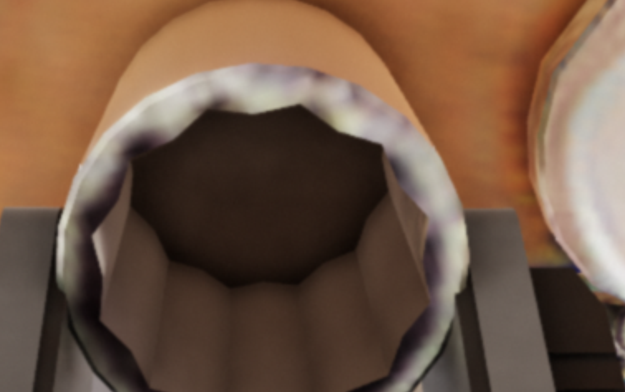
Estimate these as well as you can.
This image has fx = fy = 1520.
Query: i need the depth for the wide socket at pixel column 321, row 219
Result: Around 6.2 in.
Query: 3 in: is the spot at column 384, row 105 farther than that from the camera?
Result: yep
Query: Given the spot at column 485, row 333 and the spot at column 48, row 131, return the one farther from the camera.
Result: The spot at column 48, row 131 is deeper.
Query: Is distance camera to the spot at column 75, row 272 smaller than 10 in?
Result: yep
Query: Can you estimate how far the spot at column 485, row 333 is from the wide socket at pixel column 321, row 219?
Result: Approximately 1.5 in.
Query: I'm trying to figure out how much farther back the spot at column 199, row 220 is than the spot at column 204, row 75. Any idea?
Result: Close to 1.4 in.
